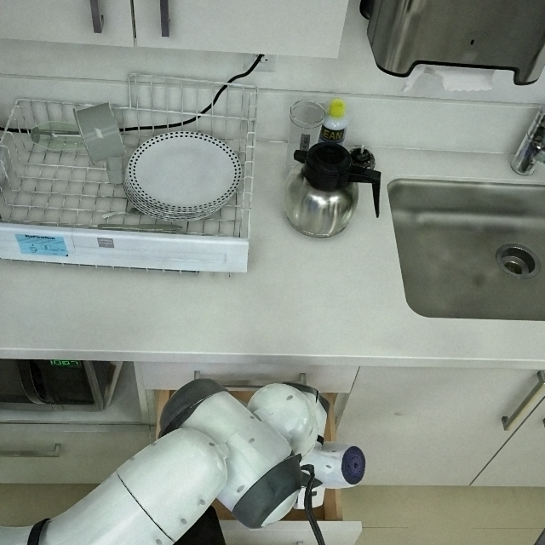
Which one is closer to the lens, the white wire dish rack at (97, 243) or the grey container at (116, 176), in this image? the white wire dish rack
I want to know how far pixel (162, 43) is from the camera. ~1.15 meters
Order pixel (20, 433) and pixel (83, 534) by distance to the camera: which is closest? pixel (83, 534)
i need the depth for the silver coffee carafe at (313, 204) ~1.47 meters
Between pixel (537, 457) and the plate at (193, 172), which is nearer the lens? the plate at (193, 172)
